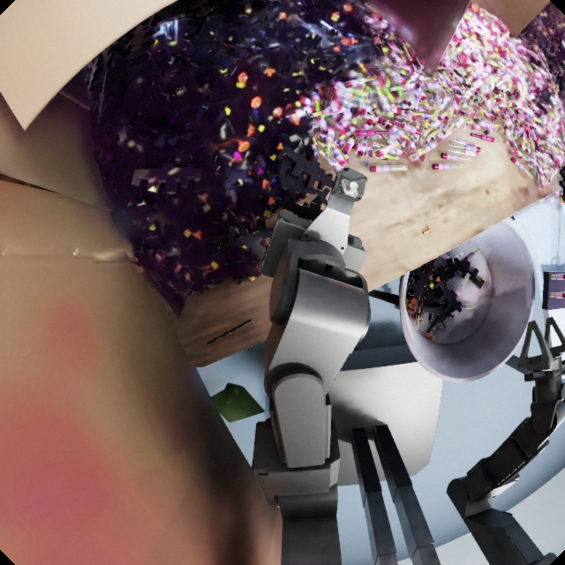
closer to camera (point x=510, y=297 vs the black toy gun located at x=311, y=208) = black toy gun located at x=311, y=208
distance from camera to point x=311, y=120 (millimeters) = 356
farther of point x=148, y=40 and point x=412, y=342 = point x=412, y=342
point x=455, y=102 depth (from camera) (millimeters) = 338
